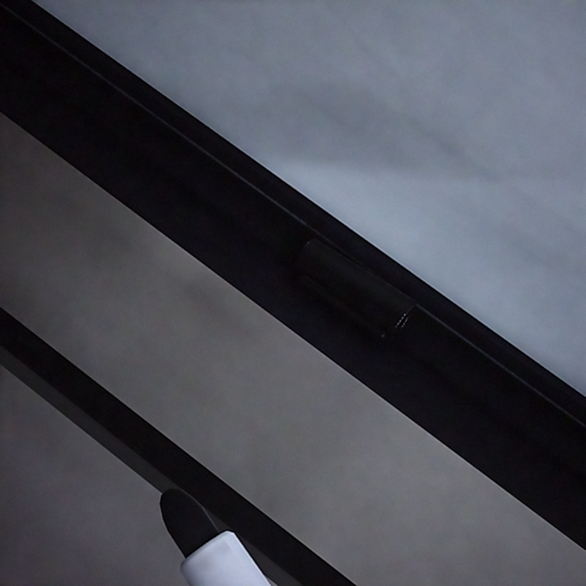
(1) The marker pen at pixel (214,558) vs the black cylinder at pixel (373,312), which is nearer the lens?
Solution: It's the marker pen.
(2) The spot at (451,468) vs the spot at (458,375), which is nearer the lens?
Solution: It's the spot at (458,375).
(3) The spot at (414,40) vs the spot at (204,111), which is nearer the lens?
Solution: It's the spot at (414,40).
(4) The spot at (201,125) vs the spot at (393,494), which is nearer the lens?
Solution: It's the spot at (201,125).
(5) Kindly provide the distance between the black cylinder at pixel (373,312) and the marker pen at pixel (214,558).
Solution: That's roughly 20.8 centimetres.
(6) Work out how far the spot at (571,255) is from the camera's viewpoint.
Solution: Somewhere near 25.6 centimetres.
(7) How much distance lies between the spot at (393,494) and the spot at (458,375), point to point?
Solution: Somewhere around 68.9 centimetres.
